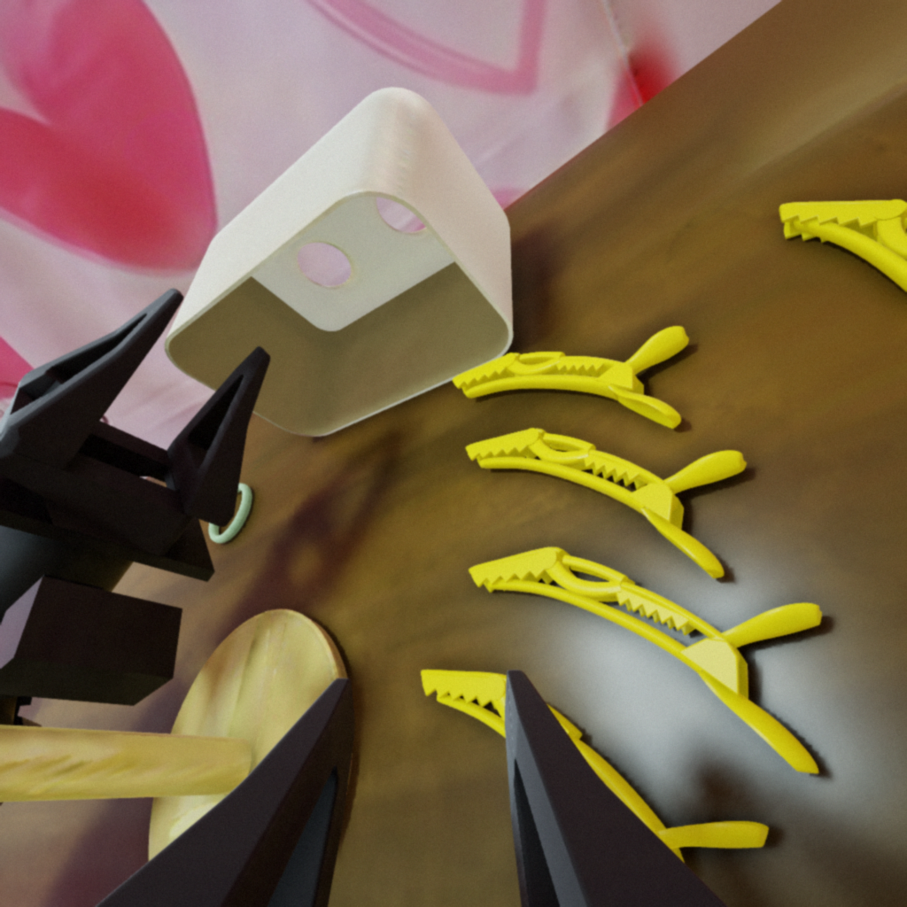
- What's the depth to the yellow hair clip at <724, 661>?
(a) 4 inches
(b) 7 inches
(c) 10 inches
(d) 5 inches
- (d) 5 inches
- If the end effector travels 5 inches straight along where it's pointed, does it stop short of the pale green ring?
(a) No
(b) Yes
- (b) Yes
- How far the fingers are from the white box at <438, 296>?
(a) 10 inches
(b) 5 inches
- (a) 10 inches
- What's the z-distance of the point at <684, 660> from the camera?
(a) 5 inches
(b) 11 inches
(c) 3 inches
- (a) 5 inches
